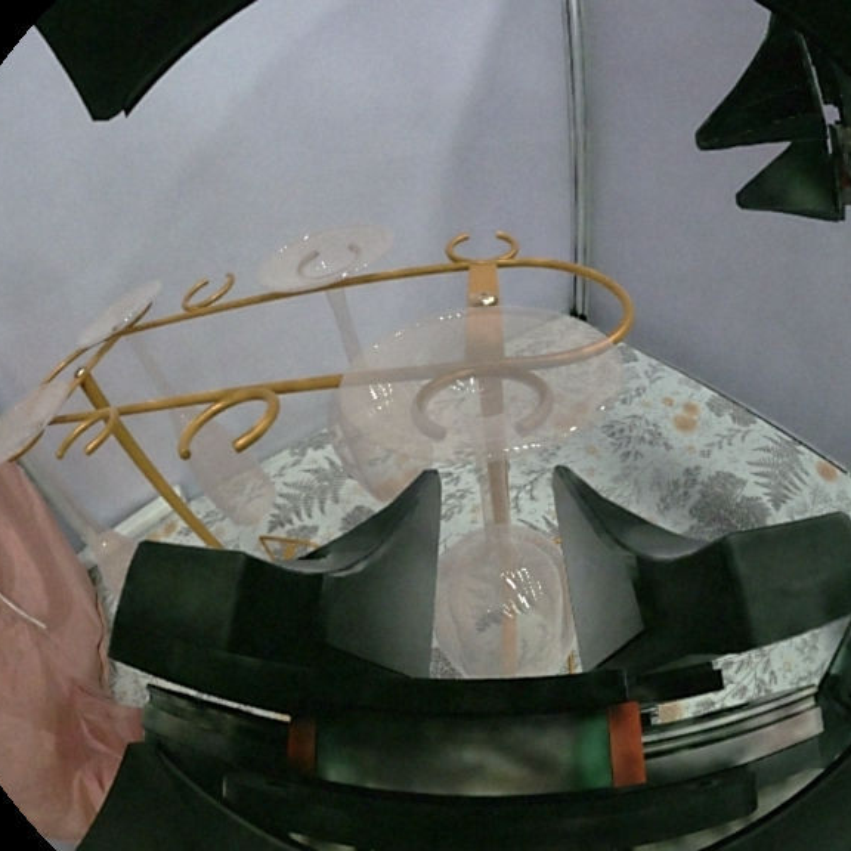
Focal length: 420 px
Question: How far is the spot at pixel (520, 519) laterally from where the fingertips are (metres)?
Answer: right: 0.038 metres

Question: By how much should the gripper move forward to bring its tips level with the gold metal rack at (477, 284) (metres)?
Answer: 0.060 metres

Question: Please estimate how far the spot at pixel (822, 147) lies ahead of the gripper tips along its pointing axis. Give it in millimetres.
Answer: 184 millimetres

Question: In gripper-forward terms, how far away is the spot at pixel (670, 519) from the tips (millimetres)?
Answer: 113 millimetres

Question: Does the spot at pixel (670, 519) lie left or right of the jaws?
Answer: right

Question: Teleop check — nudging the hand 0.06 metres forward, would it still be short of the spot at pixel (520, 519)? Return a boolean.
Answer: true

